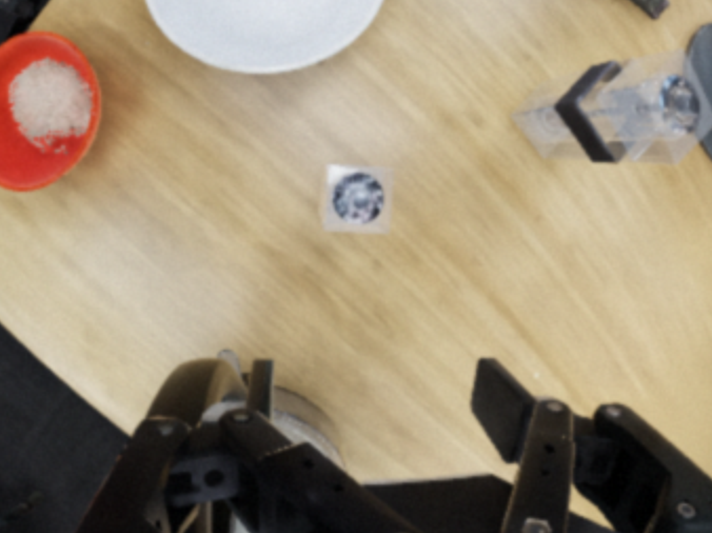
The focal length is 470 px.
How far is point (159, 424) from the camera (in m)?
0.108
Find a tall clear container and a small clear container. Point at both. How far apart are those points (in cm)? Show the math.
Tall clear container: at (651, 119), depth ≈ 16.5 cm
Small clear container: at (365, 205), depth ≈ 23.7 cm
Gap in the image plane ≈ 13.7 cm
Depth gap = 23.7 − 16.5 = 7.2 cm
Straight-line distance = √(gap in the image plane² + depth gap²) = √(13.7² + 7.2²) = 15.5 cm
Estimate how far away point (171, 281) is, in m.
0.345
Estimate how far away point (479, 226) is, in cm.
33.0
